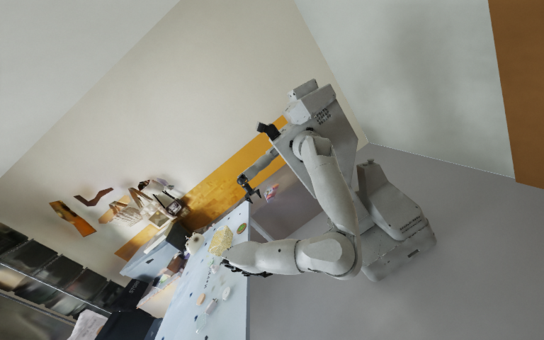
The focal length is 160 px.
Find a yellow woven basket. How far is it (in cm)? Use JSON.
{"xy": [221, 248], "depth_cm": 113.4}
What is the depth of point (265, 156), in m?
1.459
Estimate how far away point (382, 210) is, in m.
1.009
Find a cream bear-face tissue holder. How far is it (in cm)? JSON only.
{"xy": [192, 246], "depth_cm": 144.2}
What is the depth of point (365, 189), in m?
1.075
